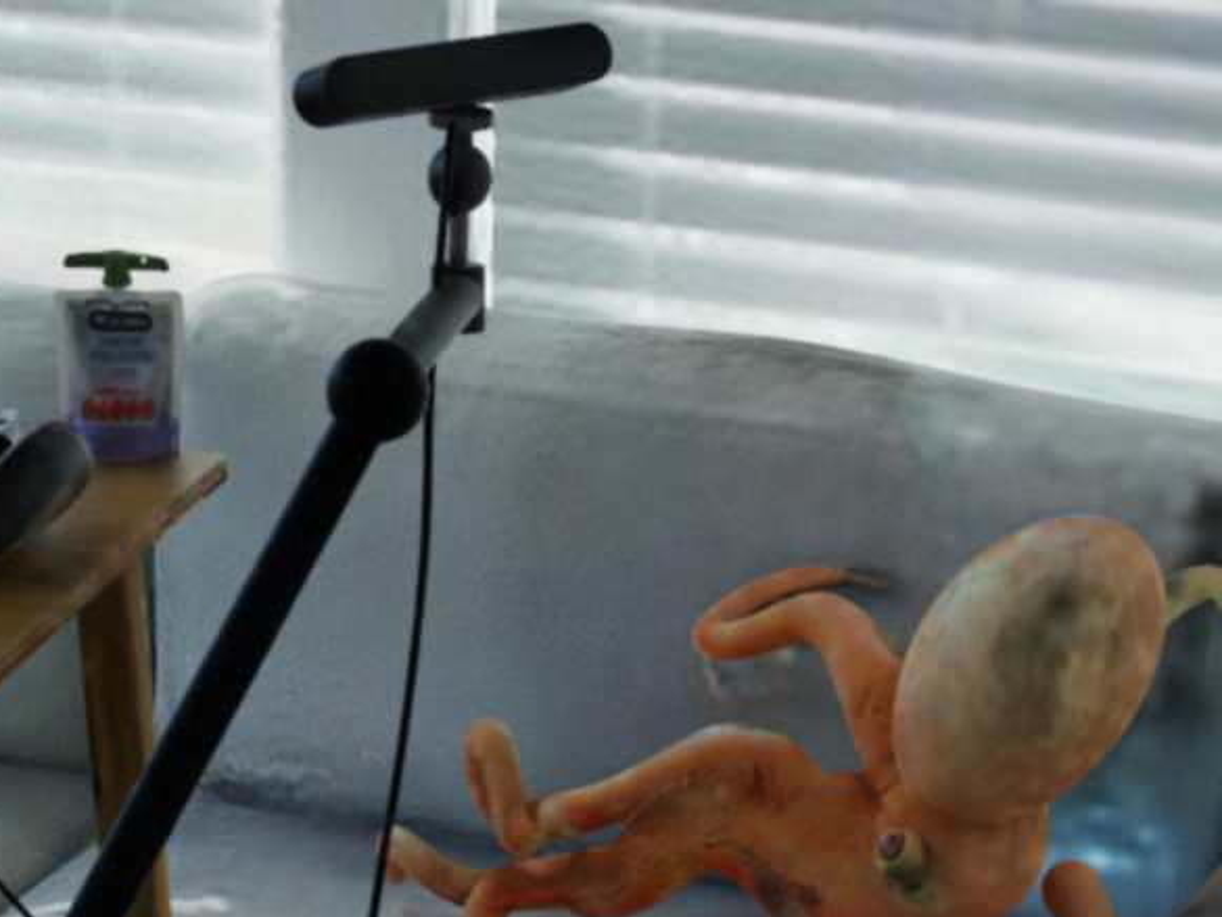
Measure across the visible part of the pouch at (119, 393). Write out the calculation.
True size ≈ 11.1 cm
Edge pixels: (119, 286), (119, 465)
Size in the image = 465 − 286 = 179 px
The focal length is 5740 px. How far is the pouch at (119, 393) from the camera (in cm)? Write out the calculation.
Depth = focal length × true size / size in the image = 5740 × 11.1 / 179 = 355.9 cm
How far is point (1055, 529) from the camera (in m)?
3.80
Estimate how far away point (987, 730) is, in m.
3.79
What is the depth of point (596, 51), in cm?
285.0
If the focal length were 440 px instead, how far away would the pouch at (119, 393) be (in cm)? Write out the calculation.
Depth = focal length × true size / size in the image = 440 × 11.1 / 179 = 27.3 cm
